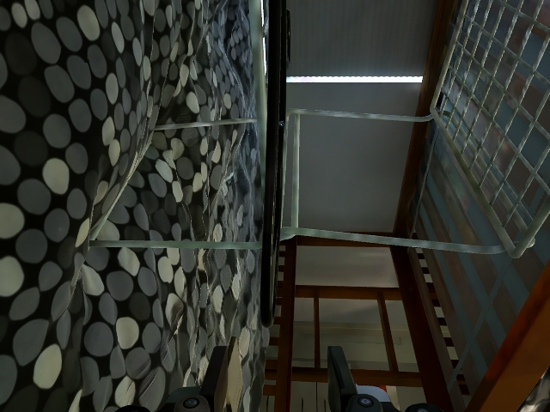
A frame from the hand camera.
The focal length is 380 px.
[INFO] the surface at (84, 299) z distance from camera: 32.1 centimeters
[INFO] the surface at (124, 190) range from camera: 43.8 centimeters
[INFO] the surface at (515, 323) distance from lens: 82.4 centimeters
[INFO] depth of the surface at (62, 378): 27.6 centimeters
